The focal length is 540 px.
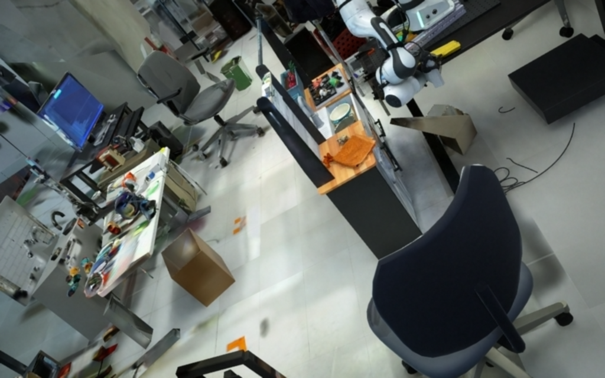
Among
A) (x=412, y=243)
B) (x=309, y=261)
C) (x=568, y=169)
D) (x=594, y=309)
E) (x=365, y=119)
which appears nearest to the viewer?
(x=412, y=243)

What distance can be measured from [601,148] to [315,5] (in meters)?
1.942

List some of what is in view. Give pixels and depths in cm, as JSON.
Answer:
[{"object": "orange towel", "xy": [349, 153], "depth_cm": 247.1}]

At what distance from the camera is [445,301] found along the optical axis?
136.5cm

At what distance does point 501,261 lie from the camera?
144.4 cm

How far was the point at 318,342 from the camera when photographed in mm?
2615

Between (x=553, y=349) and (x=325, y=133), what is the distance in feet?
4.676

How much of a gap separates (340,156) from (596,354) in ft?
4.183

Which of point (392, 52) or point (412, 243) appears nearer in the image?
point (412, 243)

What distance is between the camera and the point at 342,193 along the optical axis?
2.477m

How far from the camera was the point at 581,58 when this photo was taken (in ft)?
8.913

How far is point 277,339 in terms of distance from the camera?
278.3 centimetres

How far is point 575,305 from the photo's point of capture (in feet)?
6.639

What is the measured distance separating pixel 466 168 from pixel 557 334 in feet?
3.484

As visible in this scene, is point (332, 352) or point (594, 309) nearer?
point (594, 309)

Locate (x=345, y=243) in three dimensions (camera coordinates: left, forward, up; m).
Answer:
(-0.242, 2.997, -0.305)

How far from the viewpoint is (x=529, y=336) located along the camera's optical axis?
6.697ft

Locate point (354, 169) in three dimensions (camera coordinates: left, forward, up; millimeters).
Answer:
(-230, 2397, 88)
